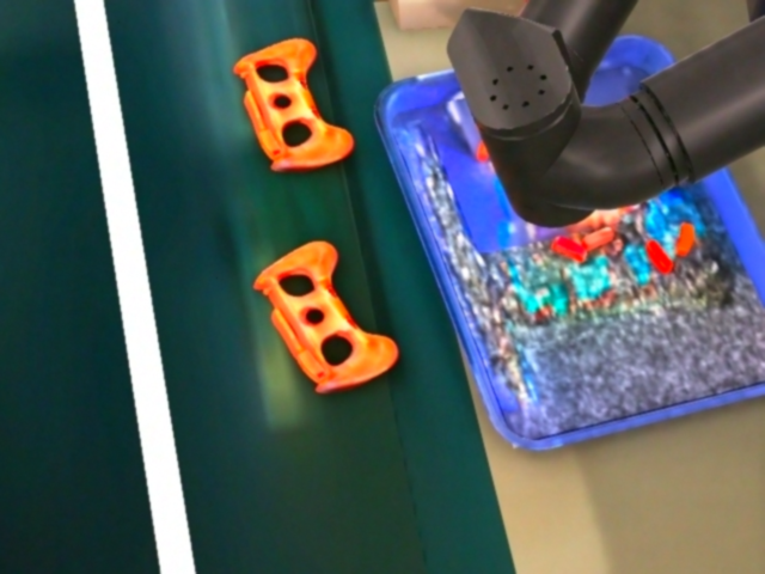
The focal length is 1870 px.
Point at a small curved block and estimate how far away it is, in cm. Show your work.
Location: (580, 254)
Endpoints: (553, 241), (585, 255)
Apparent size = √((585 − 553)² + (255 − 241)²) = 35 px
True size ≈ 3.3 cm
Depth = focal length × true size / apparent size = 1870 × 3.3 / 35 = 176.3 cm
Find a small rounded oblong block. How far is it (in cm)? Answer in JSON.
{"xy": [607, 234], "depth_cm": 175.4}
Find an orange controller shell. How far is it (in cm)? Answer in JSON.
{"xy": [322, 147], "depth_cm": 176.7}
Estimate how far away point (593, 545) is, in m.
1.613
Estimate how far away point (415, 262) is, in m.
1.742
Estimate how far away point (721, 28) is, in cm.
192.8
